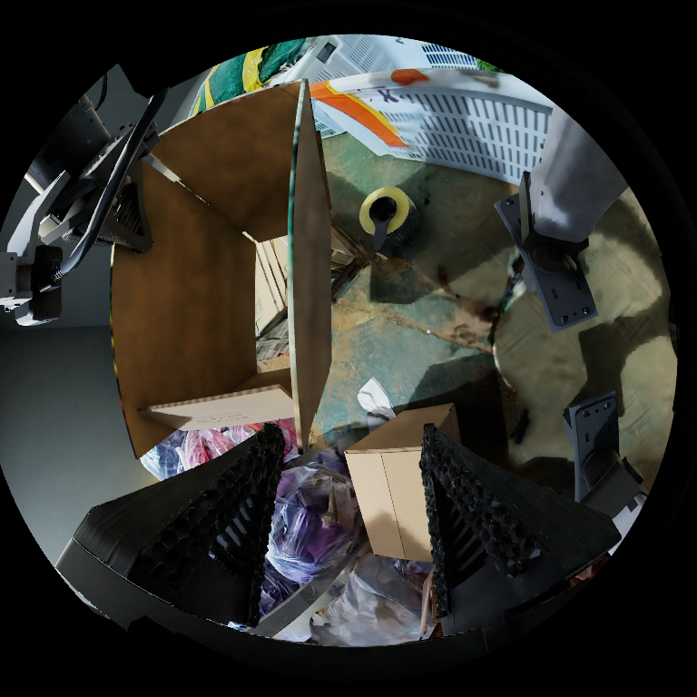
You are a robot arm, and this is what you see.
the tape dispenser located at 368,217–point 112,234 distance: 23 in.
the flat box located at 274,263 compared to the tape dispenser located at 368,217, nearer: The flat box.
depth reading for the cardboard box located at 156,348: 7 in.
the cardboard box located at 156,348 to the flat box located at 274,263 dist: 15 in.
